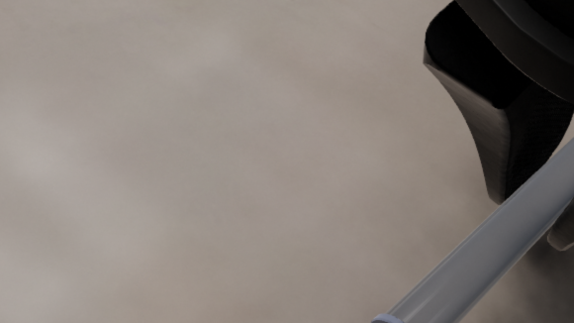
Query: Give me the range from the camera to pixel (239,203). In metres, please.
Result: 0.178 m
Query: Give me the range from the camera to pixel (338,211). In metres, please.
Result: 0.177 m
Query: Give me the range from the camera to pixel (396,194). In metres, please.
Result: 0.182 m
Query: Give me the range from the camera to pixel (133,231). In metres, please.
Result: 0.170 m
